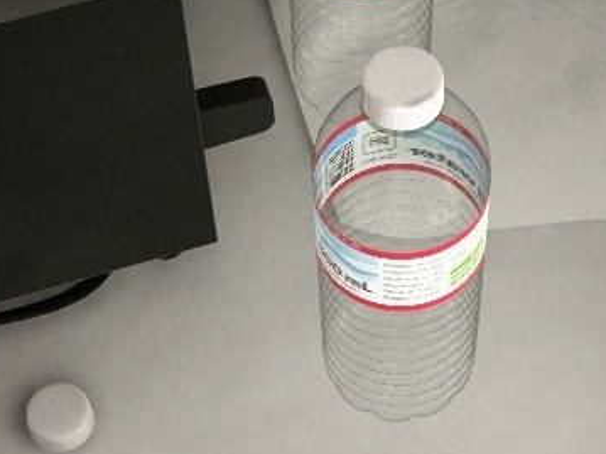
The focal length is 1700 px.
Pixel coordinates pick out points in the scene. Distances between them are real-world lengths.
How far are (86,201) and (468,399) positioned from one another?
0.18 metres

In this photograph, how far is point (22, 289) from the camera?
2.318 feet

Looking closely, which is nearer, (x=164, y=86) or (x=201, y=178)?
(x=164, y=86)

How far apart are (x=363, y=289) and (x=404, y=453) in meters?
0.11

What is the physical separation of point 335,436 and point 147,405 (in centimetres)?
8.0

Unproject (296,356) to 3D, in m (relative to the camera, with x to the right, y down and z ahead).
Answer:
(-0.003, 0.055, 0.719)

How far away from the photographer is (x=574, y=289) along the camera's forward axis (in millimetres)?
731

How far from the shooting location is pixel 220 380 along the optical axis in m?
0.71

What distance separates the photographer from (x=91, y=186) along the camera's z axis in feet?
2.17

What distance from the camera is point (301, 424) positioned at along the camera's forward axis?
27.62 inches

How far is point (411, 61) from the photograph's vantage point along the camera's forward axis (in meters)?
0.55

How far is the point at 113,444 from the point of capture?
700mm

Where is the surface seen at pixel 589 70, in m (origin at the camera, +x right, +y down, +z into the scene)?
(0.132, -0.072, 0.788)

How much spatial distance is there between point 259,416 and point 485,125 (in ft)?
0.58

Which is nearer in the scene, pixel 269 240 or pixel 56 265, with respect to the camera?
pixel 56 265

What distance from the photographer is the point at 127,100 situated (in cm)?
62.7

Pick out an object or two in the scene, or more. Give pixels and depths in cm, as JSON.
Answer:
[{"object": "clear water bottle", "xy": [417, 262], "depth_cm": 58.8}, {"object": "bottle cap", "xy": [59, 427], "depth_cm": 69.1}]

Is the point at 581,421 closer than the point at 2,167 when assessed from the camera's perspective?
No
